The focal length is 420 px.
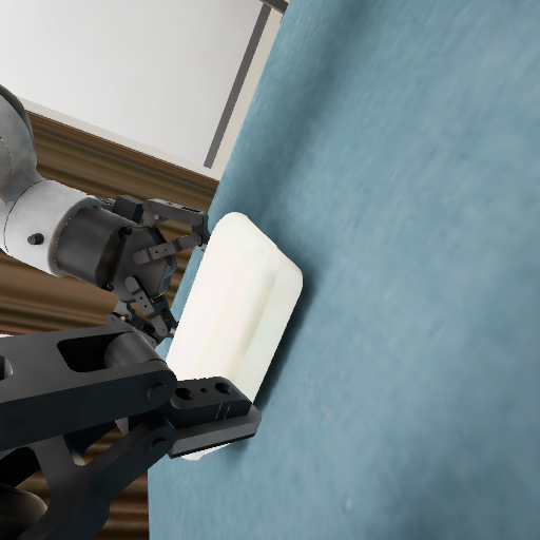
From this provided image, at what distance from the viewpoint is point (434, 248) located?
0.663 feet

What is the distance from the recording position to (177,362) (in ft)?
1.159

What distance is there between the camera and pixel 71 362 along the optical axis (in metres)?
0.107

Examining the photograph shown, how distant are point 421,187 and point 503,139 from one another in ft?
0.153

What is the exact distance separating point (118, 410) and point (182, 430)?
3.0 cm

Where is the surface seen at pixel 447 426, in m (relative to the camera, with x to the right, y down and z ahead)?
(0.073, 0.064, 0.171)

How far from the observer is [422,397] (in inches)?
7.31

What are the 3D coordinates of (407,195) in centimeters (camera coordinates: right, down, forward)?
(7.6, -4.1, 22.9)

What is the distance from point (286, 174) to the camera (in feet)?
1.273

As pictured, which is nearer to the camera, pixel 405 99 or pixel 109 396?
pixel 109 396

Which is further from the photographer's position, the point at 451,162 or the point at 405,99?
the point at 405,99

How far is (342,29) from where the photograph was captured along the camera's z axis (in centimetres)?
36.0

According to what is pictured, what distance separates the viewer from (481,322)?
0.555 feet

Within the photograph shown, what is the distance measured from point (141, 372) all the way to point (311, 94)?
347 mm

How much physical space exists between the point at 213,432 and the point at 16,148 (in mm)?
348

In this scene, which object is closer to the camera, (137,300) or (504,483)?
(504,483)

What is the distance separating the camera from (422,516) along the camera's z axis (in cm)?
17.1
